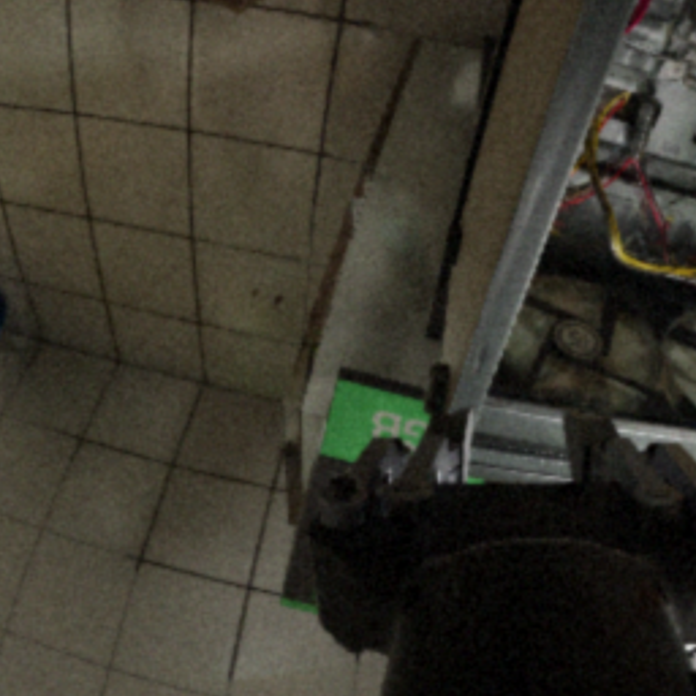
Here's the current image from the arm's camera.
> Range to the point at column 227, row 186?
About 1.41 meters
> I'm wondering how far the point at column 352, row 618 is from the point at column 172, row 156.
About 1.41 meters
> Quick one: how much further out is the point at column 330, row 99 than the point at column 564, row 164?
About 1.00 meters
